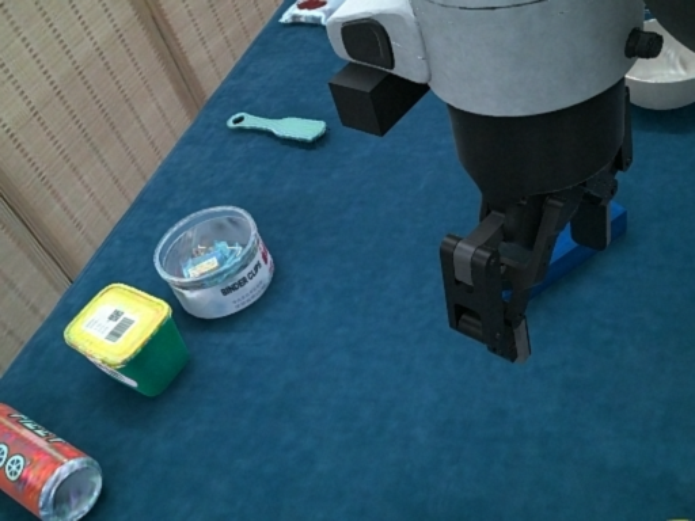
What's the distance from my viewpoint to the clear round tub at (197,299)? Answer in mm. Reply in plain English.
I'd estimate 685 mm.
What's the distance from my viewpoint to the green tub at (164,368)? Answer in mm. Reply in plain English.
I'd estimate 647 mm.
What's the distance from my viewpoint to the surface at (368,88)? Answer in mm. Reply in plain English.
I'd estimate 309 mm.
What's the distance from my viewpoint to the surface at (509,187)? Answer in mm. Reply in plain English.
I'd estimate 305 mm.
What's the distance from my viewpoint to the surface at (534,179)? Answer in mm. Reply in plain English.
I'd estimate 297 mm.
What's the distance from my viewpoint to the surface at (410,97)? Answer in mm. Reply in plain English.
I'd estimate 331 mm.
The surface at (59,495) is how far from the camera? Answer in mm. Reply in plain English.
Close to 563 mm.
